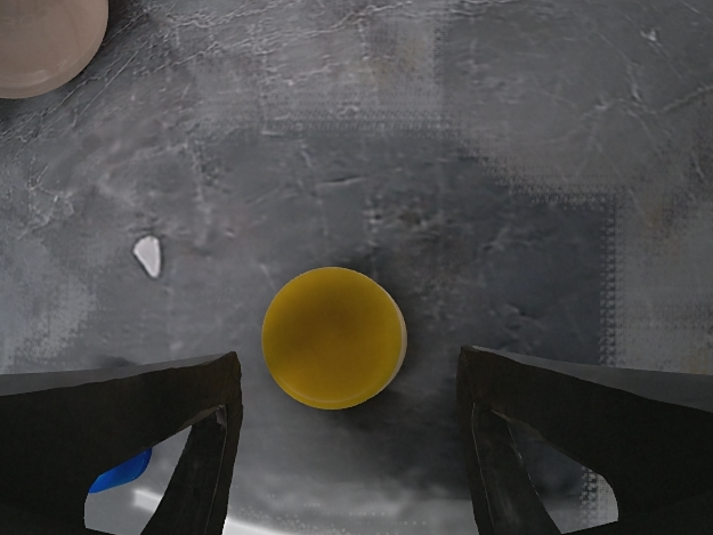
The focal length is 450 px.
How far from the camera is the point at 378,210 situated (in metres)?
0.111

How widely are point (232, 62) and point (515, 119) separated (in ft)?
0.281

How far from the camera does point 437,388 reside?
101 millimetres

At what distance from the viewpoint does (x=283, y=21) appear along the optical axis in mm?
126

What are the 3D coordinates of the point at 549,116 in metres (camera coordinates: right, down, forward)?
(0.051, -0.039, 0.107)

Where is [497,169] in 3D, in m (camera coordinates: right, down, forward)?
(0.035, -0.024, 0.107)

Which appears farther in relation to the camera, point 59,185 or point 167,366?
point 59,185

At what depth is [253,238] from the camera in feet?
0.376

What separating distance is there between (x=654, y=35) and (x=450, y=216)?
3.57 inches

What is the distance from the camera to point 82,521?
0.031 metres

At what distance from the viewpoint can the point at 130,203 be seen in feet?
0.405

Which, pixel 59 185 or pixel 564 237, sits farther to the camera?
pixel 59 185

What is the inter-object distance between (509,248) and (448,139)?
0.103 ft

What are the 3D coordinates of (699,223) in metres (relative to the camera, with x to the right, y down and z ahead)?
(0.091, -0.011, 0.096)

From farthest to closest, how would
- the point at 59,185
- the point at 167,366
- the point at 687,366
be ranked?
the point at 59,185 → the point at 687,366 → the point at 167,366

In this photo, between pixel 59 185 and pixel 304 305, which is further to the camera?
pixel 59 185

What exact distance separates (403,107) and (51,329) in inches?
4.99

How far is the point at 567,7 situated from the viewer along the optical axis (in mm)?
112

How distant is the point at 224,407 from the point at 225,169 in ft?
0.224

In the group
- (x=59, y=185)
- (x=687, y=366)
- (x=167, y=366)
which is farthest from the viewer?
(x=59, y=185)

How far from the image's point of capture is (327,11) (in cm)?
12.4

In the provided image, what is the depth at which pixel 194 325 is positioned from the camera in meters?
0.113

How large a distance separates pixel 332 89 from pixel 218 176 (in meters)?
0.040
